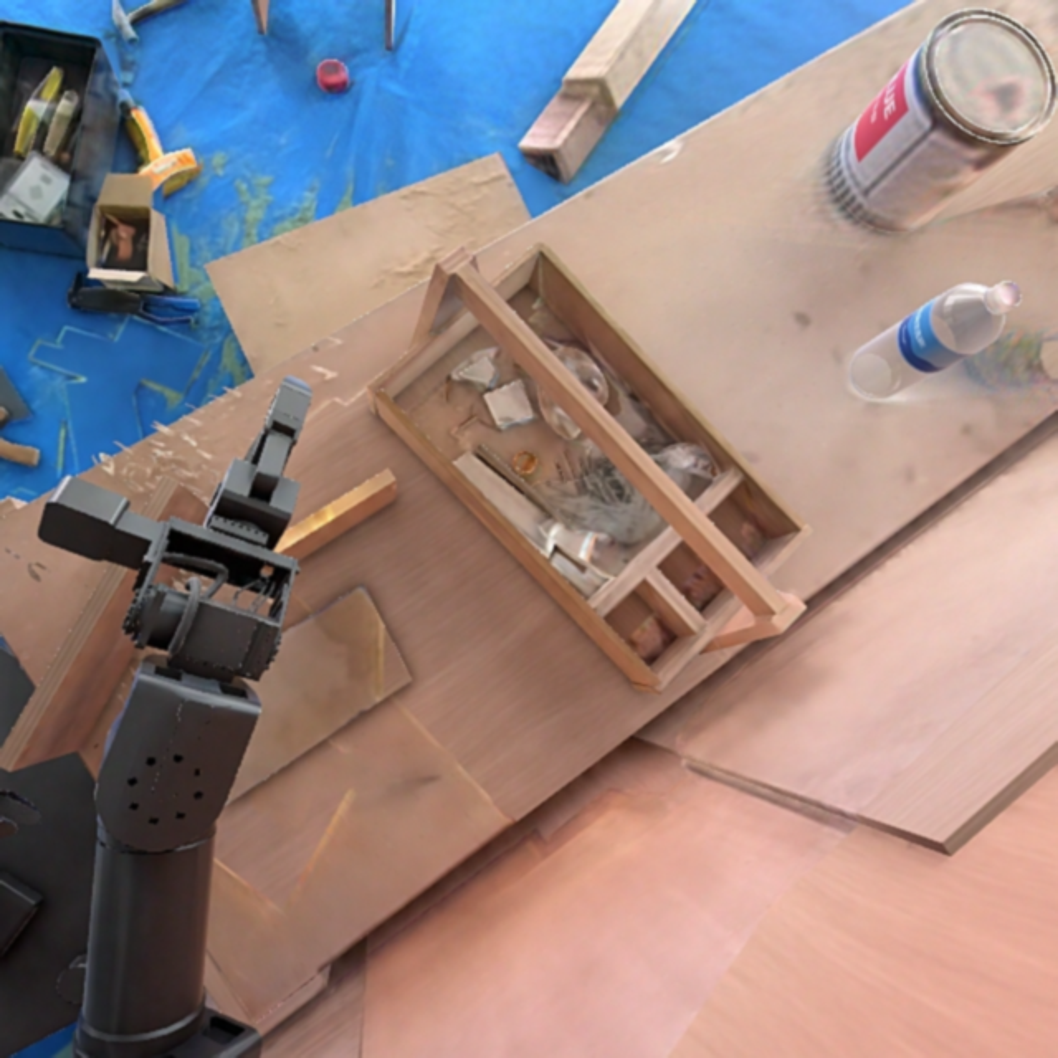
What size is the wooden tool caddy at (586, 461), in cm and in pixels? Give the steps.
True size ≈ 50.3 cm
Endpoints: (426, 292), (755, 640)
Apparent size = √((755 - 426)² + (640 - 292)²) = 479 px
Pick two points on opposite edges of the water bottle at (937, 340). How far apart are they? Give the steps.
True size ≈ 7.6 cm
Endpoints: (921, 307), (950, 365)
Apparent size = √((950 - 921)² + (365 - 307)²) = 65 px
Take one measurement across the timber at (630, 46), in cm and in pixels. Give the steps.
True size ≈ 14.0 cm
Endpoints: (601, 26), (652, 62)
Apparent size = √((652 - 601)² + (62 - 26)²) = 62 px
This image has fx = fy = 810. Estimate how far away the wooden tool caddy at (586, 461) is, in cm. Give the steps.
Distance from the camera = focal length · true size / apparent size = 810 · 50.3 / 479 = 85.1 cm
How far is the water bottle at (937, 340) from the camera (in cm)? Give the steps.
Distance from the camera = focal length · true size / apparent size = 810 · 7.6 / 65 = 94.7 cm
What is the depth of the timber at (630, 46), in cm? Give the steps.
Distance from the camera = focal length · true size / apparent size = 810 · 14.0 / 62 = 182.9 cm
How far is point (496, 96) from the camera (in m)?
1.849
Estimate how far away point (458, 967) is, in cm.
73.7
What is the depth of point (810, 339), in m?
1.092
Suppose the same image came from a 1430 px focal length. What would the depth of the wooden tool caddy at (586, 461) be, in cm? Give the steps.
Distance from the camera = focal length · true size / apparent size = 1430 · 50.3 / 479 = 150.2 cm
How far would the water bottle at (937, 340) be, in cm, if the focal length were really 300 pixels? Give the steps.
Distance from the camera = focal length · true size / apparent size = 300 · 7.6 / 65 = 35.1 cm
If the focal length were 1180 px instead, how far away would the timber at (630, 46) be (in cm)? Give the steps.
Distance from the camera = focal length · true size / apparent size = 1180 · 14.0 / 62 = 266.5 cm
